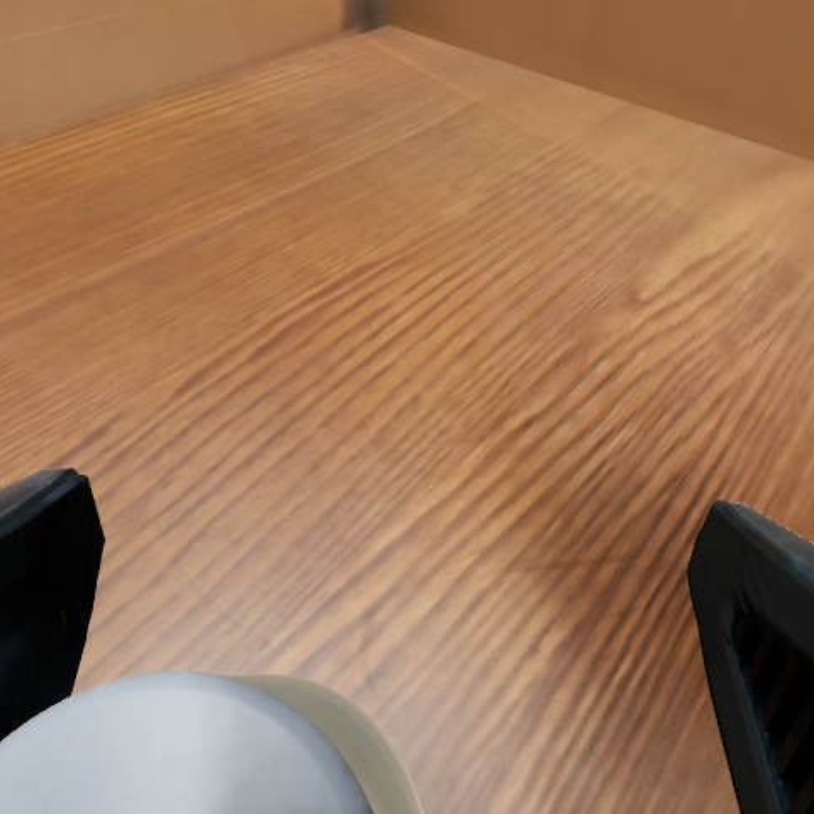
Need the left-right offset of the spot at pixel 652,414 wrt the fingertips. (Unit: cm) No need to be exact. 11 cm to the right
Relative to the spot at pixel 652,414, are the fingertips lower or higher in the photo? Lower
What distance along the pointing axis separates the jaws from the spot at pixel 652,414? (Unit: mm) Around 191 mm
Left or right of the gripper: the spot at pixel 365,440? Left
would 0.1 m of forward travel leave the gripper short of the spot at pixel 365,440 Yes
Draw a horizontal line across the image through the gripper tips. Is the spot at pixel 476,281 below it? No
